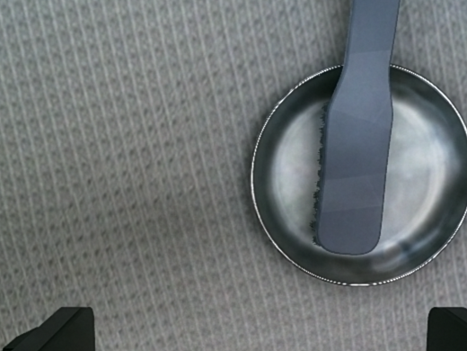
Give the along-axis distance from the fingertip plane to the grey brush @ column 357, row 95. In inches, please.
4.8

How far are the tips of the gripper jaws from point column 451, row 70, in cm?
23.2

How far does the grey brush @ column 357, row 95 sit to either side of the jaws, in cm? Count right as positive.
6.6

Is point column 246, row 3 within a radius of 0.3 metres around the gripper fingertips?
Yes.

